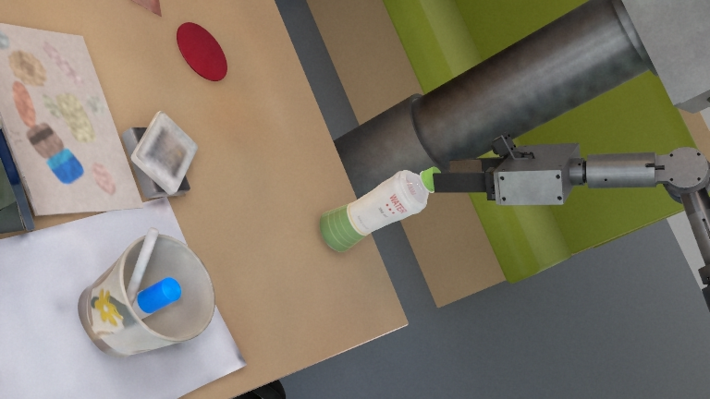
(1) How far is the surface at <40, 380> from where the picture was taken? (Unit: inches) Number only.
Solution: 28.0
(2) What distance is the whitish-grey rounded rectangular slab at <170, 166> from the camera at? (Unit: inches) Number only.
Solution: 36.6
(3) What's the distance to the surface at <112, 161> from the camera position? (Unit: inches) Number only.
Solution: 35.1
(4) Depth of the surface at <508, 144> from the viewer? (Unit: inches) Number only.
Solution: 40.9
